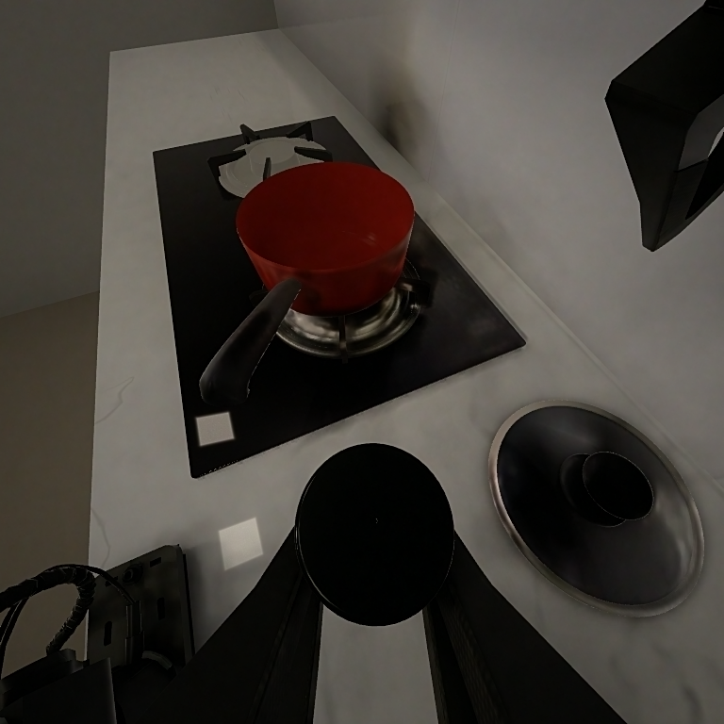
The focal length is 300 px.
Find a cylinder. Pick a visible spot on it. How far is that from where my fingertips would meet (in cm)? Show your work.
Where the fingertips would meet: pixel (371, 508), depth ≈ 9.4 cm
Cylinder: pixel (378, 492), depth ≈ 5.9 cm
Forward = object depth - fingertip depth = 5.9 - 9.4 = -3.5 cm
Right of the fingertips ≈ 0.0 cm
Down from the fingertips ≈ -2.0 cm
Total distance = sqrt(forward^2 + right^2 + down^2) = sqrt((-3.5)^2 + 0.0^2 + (-2.0)^2) = 4.0 cm
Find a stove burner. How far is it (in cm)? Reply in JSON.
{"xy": [419, 287], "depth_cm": 38.9}
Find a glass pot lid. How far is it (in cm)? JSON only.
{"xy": [609, 527], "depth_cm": 26.8}
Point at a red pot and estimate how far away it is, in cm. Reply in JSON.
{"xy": [306, 245], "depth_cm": 41.9}
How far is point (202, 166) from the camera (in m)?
0.62
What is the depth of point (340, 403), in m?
0.35
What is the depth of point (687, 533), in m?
0.27
